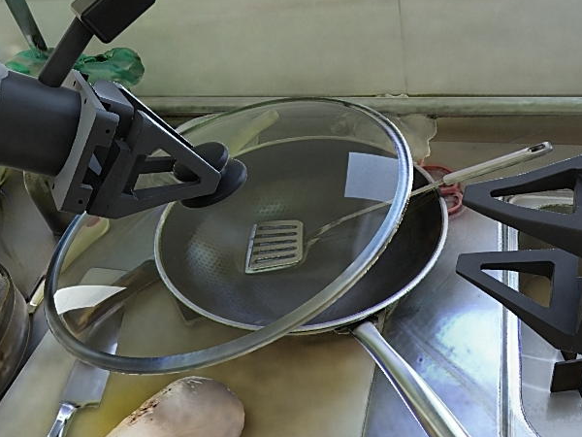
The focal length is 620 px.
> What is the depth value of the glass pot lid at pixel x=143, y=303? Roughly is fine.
16 in.
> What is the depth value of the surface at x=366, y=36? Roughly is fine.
33 in.
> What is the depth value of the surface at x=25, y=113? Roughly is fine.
14 in.
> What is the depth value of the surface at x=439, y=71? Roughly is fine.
33 in.
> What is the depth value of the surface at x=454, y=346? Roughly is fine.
26 in.
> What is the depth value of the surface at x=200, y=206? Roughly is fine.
17 in.
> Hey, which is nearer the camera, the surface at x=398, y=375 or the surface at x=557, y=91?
The surface at x=398, y=375.
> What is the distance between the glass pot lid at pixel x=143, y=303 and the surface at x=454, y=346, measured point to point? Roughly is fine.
15 in.
